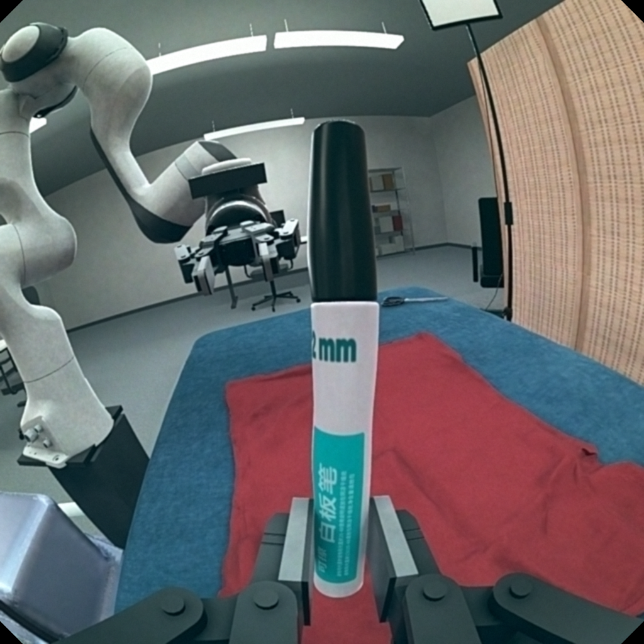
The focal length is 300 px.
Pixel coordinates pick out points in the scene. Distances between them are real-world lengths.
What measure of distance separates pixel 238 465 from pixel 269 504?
0.243 ft

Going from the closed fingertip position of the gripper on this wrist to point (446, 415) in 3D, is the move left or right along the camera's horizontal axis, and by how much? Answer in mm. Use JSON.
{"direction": "right", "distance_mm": 152}

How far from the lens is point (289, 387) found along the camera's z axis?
48.5 centimetres

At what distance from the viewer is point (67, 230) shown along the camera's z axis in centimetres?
36.3

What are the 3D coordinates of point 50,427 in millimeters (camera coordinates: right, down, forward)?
(-424, 165, 317)

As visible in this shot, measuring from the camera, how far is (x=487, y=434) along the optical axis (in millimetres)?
300

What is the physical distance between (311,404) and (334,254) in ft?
1.240

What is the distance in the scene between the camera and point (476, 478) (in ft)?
0.805

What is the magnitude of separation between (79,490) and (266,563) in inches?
22.75

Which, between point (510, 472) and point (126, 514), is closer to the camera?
point (510, 472)

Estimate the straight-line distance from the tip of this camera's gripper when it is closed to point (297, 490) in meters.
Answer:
0.232

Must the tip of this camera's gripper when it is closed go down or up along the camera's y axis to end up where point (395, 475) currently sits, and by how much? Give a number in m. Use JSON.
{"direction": "down", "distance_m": 0.087}

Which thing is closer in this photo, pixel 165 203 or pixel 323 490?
pixel 323 490

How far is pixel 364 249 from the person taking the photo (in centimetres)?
6.7

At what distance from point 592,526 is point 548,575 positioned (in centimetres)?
7.1

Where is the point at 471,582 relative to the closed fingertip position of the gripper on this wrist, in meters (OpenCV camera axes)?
(0.105, 0.127, 0.066)

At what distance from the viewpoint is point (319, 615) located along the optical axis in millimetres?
151

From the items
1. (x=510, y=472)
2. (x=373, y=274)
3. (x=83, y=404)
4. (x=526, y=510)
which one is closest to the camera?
(x=373, y=274)

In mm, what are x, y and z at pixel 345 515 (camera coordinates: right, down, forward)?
(6, 53, 71)

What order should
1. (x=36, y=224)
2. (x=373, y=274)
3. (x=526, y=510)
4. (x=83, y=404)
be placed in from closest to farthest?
1. (x=373, y=274)
2. (x=526, y=510)
3. (x=36, y=224)
4. (x=83, y=404)

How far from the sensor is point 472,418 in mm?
333

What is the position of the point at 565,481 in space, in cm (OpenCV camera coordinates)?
(23.5, 15.4, 19.7)

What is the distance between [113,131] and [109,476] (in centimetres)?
54.3

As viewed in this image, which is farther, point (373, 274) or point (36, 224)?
point (36, 224)

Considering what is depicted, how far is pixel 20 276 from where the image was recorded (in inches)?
11.27

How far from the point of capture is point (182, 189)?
362mm

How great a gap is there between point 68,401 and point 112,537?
0.331 meters
